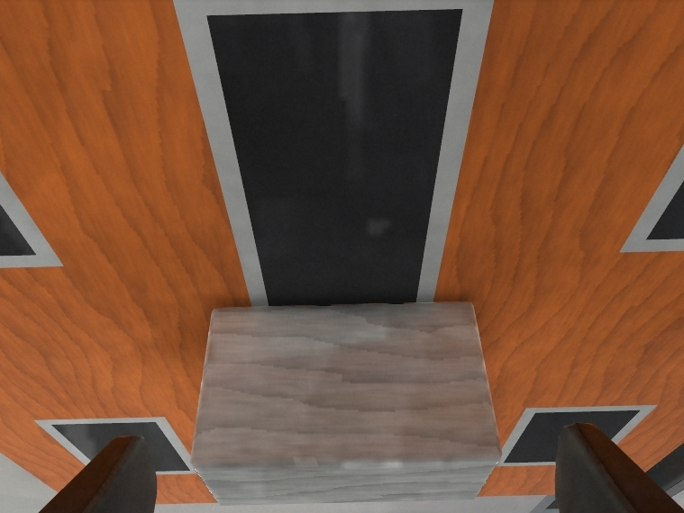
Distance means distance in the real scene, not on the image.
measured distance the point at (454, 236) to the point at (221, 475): 50 millimetres
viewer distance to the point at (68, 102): 65 millimetres
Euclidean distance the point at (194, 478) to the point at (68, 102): 141 millimetres
